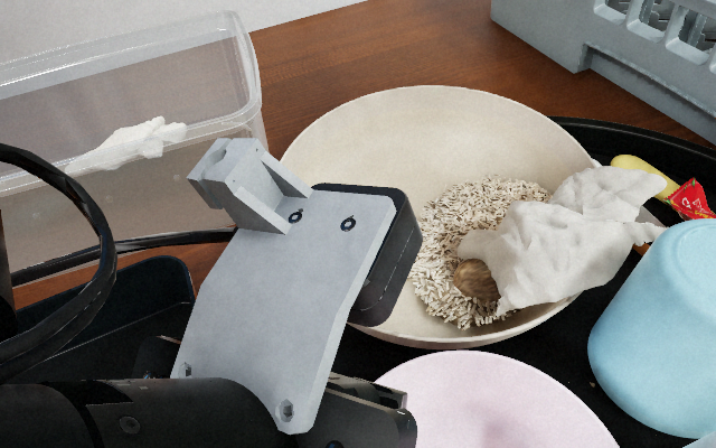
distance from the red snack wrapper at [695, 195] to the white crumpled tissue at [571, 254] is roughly 123 mm
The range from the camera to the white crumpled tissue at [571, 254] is 230 mm.
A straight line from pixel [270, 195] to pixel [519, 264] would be 141 mm long.
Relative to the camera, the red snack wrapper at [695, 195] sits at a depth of 289 mm.
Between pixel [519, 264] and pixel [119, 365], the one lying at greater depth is pixel [119, 365].
